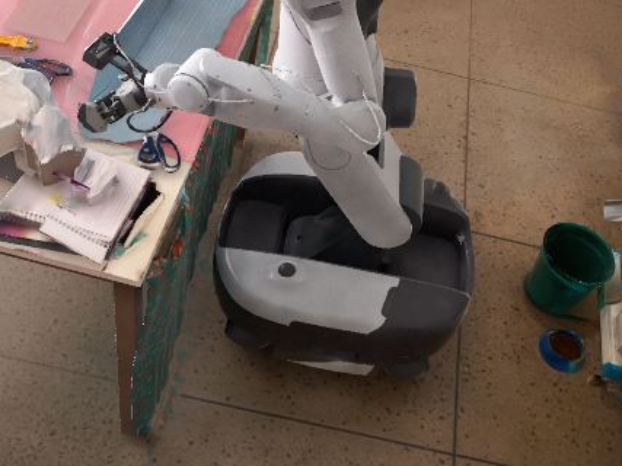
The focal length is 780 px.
Q: What is the depth value of the crumpled whitish block at 96,174?
(A) 5.0 feet
(B) 22.8 feet
(C) 10.7 feet
A: (A)
Q: From this vantage point, how far off is the green plastic bin at 567,262?
(A) 8.7 feet
(B) 34.0 feet
(C) 17.2 feet
A: (A)
Q: How far away does the blue pet food bowl at 570,360 sit from the point where this was shot?
(A) 14.0 feet
(B) 7.9 feet
A: (B)
Q: Range to the navy-handled scissors at 156,149?
(A) 12.5 feet
(B) 5.5 feet
(C) 3.6 feet
(D) 8.3 feet
A: (B)
Q: Which is closer to where the photo was taken from, the spot at pixel 287,37 or the spot at pixel 268,118?
(A) the spot at pixel 268,118
(B) the spot at pixel 287,37
A: (A)
Q: How far off is the white lined notebook at 44,224 from whoever took this picture?
(A) 4.8 feet
(B) 9.2 feet
(C) 17.7 feet
(D) 33.9 feet
A: (A)
Q: Taking the spot at pixel 261,289 as the closer one, how much farther is the spot at pixel 506,353?
(A) 1.3 feet
(B) 5.8 feet
(C) 0.6 feet
(D) 2.8 feet
A: (A)
